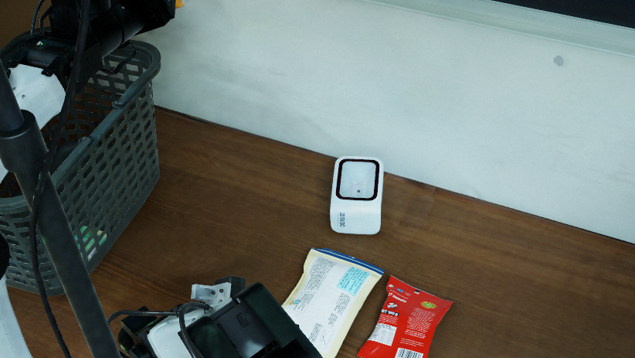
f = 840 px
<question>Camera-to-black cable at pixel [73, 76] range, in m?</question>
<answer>The depth of the black cable at pixel [73, 76] is 0.54 m.</answer>
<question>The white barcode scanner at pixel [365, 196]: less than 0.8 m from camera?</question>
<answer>no</answer>
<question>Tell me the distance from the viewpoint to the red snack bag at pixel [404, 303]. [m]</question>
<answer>The red snack bag at pixel [404, 303] is at a depth of 1.34 m.</answer>
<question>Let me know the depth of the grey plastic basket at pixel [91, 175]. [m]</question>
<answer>From the lens, the grey plastic basket at pixel [91, 175] is about 1.35 m away.</answer>
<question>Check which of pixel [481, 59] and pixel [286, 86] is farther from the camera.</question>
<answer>Checking pixel [481, 59] against pixel [286, 86], the farther from the camera turns out to be pixel [286, 86].</answer>
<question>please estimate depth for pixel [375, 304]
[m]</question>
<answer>In this image, the depth of pixel [375, 304] is roughly 1.38 m.</answer>
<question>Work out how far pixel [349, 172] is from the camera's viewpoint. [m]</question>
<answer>From where the picture was taken, pixel [349, 172] is about 1.52 m away.</answer>
